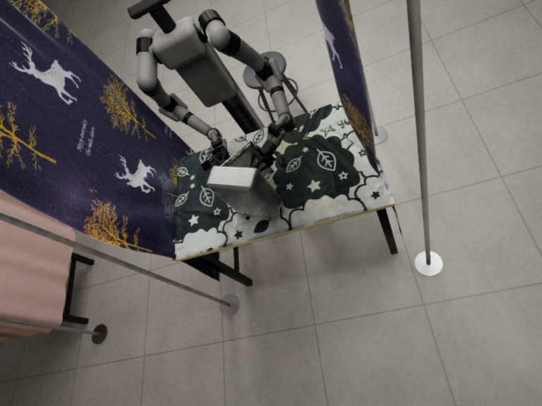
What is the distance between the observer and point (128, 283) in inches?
106.11

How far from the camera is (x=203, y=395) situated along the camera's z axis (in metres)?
2.106

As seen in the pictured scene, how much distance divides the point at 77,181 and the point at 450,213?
1.870 m

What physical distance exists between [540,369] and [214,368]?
166.2 cm

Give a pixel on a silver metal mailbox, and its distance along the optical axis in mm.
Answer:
(224, 181), 1388 mm

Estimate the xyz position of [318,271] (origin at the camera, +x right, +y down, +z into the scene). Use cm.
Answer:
(29.0, 42.0, 215.7)

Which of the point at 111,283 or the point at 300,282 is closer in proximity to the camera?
the point at 300,282

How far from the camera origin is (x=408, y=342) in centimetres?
181.1

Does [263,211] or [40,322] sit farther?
[40,322]

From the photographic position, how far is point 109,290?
274.2 centimetres

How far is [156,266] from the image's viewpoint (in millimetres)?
2665

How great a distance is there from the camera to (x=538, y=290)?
5.567 feet

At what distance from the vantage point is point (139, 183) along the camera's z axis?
1.596 meters

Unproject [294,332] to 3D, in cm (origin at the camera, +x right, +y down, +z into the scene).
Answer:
(13.7, 75.3, 205.7)

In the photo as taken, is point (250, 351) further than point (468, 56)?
No

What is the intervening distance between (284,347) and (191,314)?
696mm

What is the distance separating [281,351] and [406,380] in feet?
2.202

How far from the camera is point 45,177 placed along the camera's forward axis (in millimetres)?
1167
